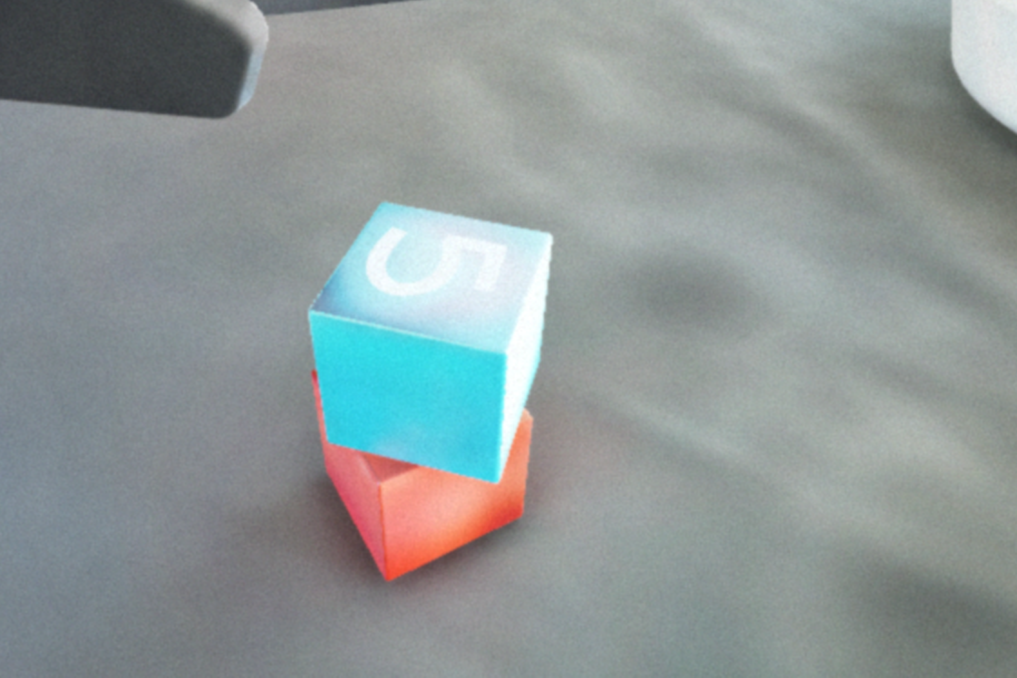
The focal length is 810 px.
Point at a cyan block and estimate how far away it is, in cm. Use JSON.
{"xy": [428, 301], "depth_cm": 11.9}
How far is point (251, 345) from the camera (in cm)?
19.6
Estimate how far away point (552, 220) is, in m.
0.240
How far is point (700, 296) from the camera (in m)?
0.217
